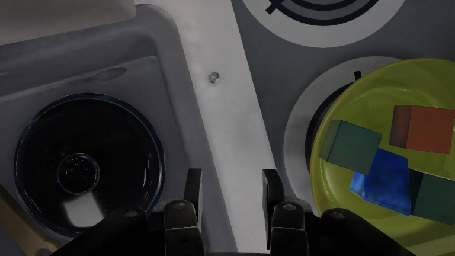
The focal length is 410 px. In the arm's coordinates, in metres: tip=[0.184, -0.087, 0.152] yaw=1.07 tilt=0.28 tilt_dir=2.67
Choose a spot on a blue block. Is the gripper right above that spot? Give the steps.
Blue block: pixel (387, 176)
Spot straight below the gripper: (232, 170)
Offset right in the image ≈ 0.091 m
Offset up in the image ≈ 0.000 m
Image right, in the arm's axes = (cos(yaw), sin(yaw)) = (cos(1.07), sin(1.07)) = (0.480, 0.877)
Image up, in the arm's axes = (-sin(yaw), cos(yaw)) = (-0.877, 0.480)
Move = offset right · image right + offset up · image up = 0.091 · (0.480, 0.877) + 0.000 · (-0.877, 0.480) = (0.044, 0.080) m
New position = tip + move = (0.184, -0.087) + (0.044, 0.080) = (0.228, -0.007) m
Length of the move = √(0.044² + 0.080²) = 0.091 m
Lined up (within 0.02 m)? 0.091 ≥ 0.02, so no
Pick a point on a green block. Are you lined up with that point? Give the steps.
Green block: pixel (346, 145)
Spot straight below the gripper: (232, 170)
Offset right in the image ≈ 0.065 m
Offset up in the image ≈ 0.019 m
Image right, in the arm's axes = (cos(yaw), sin(yaw)) = (cos(1.07), sin(1.07)) = (0.480, 0.877)
Image up, in the arm's axes = (-sin(yaw), cos(yaw)) = (-0.877, 0.480)
Move = offset right · image right + offset up · image up = 0.065 · (0.480, 0.877) + 0.019 · (-0.877, 0.480) = (0.015, 0.066) m
New position = tip + move = (0.184, -0.087) + (0.015, 0.066) = (0.199, -0.021) m
Length of the move = √(0.015² + 0.066²) = 0.068 m
Lined up (within 0.02 m)? 0.068 ≥ 0.02, so no
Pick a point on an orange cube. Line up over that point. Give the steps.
Orange cube: pixel (436, 126)
Spot straight below the gripper: (232, 170)
Offset right in the image ≈ 0.116 m
Offset up in the image ≈ 0.030 m
Image right, in the arm's axes = (cos(yaw), sin(yaw)) = (cos(1.07), sin(1.07)) = (0.480, 0.877)
Image up, in the arm's axes = (-sin(yaw), cos(yaw)) = (-0.877, 0.480)
Move = offset right · image right + offset up · image up = 0.116 · (0.480, 0.877) + 0.030 · (-0.877, 0.480) = (0.029, 0.116) m
New position = tip + move = (0.184, -0.087) + (0.029, 0.116) = (0.213, 0.029) m
Length of the move = √(0.029² + 0.116²) = 0.120 m
Lined up before the move (within 0.02 m)? 0.120 ≥ 0.02, so no
